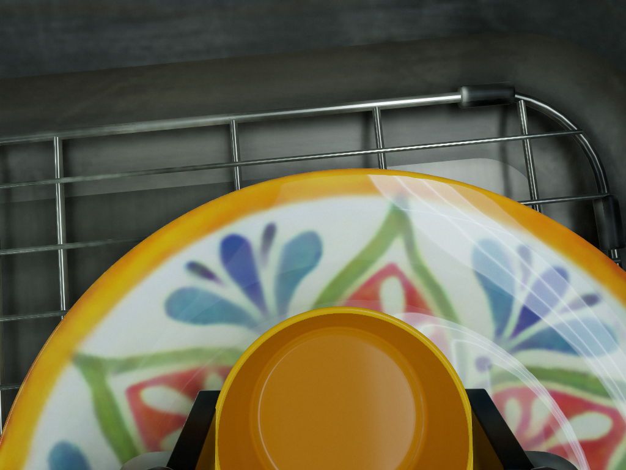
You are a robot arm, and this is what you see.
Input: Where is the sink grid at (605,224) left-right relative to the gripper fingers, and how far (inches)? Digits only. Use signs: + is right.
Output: 4
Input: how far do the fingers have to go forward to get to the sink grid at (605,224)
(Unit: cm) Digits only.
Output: 5
